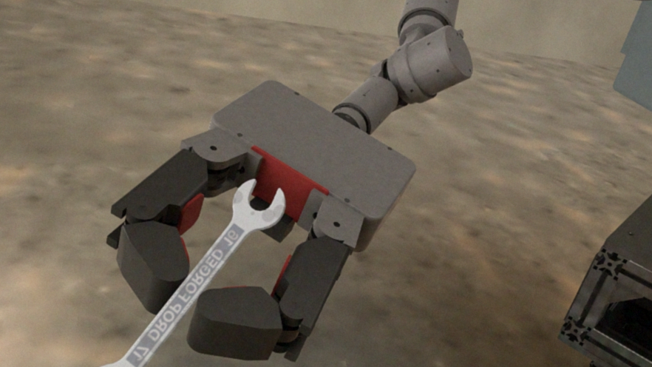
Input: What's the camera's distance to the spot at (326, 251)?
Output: Approx. 17 in
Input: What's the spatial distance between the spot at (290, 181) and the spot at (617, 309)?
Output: Approx. 29 in
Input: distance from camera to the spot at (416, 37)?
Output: Approx. 28 in
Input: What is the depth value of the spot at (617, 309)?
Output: Approx. 39 in
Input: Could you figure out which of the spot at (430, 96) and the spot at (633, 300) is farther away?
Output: The spot at (633, 300)
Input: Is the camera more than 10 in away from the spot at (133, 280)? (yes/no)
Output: Yes
